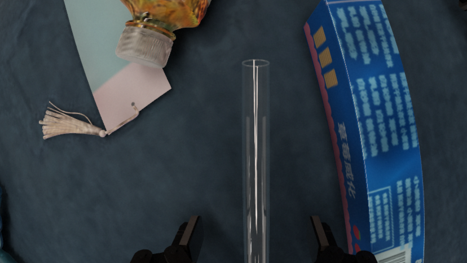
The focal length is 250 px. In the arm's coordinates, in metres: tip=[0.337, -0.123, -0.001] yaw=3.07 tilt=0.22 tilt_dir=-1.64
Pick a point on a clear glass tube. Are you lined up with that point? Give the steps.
Clear glass tube: pixel (254, 150)
Where the gripper would land: (255, 217)
Offset right in the image: about 0.000 m
Offset up in the image: about 0.055 m
Image right, in the arm's axes = (cos(yaw), sin(yaw)) = (cos(3.07), sin(3.07)) = (-0.997, 0.072)
Image up, in the arm's axes = (-sin(yaw), cos(yaw)) = (-0.072, -0.997)
Move = offset right * image right + offset up * image up = 0.000 * (-0.997, 0.072) + 0.055 * (-0.072, -0.997) = (-0.004, -0.055) m
Target = tip + move = (0.337, -0.123) + (-0.004, -0.055) = (0.333, -0.178) m
Length of the move = sqrt((-0.004)^2 + (-0.055)^2) = 0.055 m
Lined up (within 0.02 m)? 0.055 >= 0.02, so no
